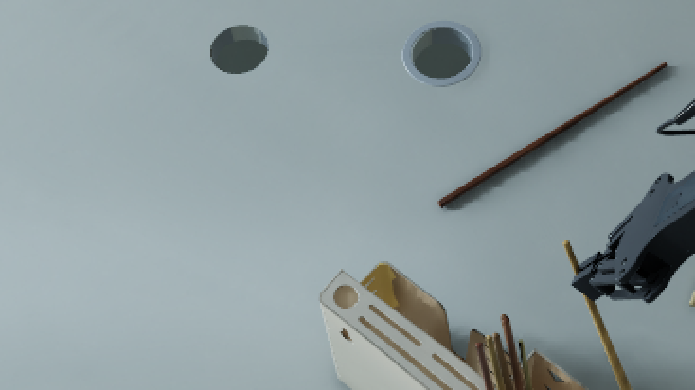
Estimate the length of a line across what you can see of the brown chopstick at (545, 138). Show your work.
Actual size ≈ 25.0 cm
Edges: (439, 205), (666, 63)
Size in the image = √((666 - 439)² + (205 - 63)²) = 268 px
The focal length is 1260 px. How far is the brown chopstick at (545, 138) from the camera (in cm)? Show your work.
Distance from the camera = focal length × actual size / size in the image = 1260 × 25.0 / 268 = 117.5 cm
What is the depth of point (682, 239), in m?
0.699
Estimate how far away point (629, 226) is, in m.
0.749
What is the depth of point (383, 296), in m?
1.067
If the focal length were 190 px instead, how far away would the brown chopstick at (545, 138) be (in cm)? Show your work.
Distance from the camera = focal length × actual size / size in the image = 190 × 25.0 / 268 = 17.7 cm
